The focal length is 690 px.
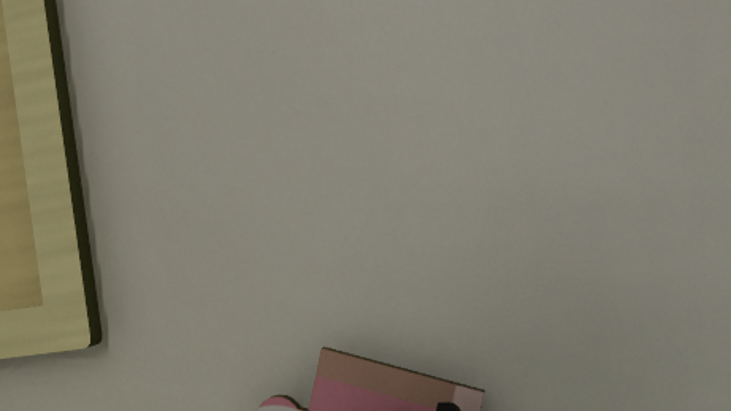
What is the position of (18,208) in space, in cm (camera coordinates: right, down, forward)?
(-6.7, 0.1, 13.6)

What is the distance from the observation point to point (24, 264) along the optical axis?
0.445ft

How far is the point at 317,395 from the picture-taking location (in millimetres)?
121

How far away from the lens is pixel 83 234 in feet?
0.437

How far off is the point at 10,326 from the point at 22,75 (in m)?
0.048

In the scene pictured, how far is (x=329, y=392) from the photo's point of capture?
120 mm

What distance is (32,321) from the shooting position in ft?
0.436

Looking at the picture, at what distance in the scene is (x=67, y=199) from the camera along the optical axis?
132mm

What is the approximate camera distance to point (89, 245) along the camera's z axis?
134 mm

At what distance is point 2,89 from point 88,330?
50mm

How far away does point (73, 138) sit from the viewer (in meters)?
0.136

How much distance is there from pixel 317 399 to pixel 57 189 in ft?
0.206

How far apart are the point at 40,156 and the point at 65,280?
0.024 m

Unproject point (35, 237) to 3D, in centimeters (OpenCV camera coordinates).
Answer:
(-6.2, 0.6, 13.3)

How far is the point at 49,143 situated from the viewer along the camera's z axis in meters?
0.133

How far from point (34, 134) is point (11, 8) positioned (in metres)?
0.024

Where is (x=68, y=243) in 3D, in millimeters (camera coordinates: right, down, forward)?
(-55, 7, 131)
